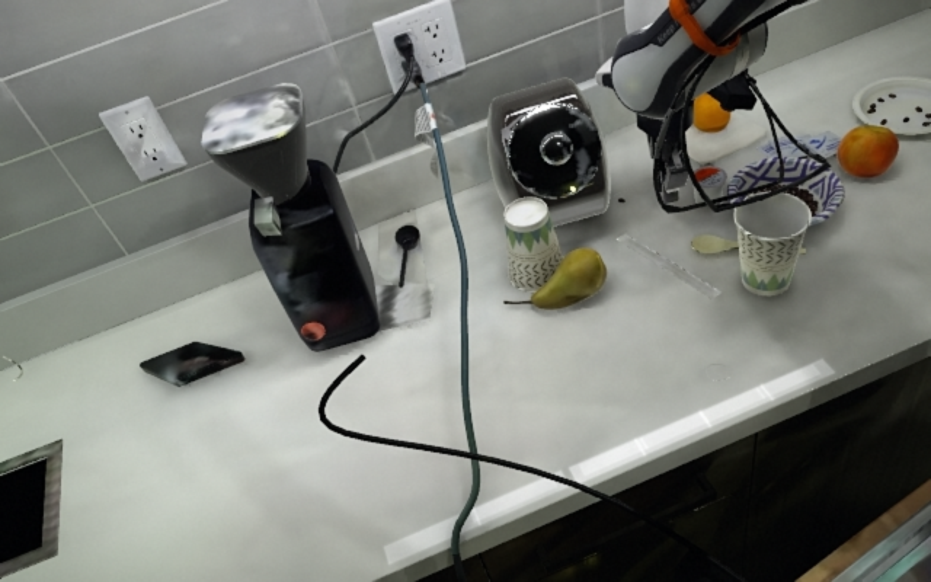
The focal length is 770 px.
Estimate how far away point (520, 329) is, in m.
1.044
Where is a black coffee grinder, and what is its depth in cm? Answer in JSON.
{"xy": [307, 256], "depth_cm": 96.3}
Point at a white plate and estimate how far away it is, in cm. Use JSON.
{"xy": [912, 92], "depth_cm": 121.1}
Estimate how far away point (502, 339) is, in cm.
103.8
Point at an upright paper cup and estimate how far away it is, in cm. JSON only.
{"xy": [776, 261], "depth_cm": 93.9}
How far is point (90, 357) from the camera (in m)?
1.188
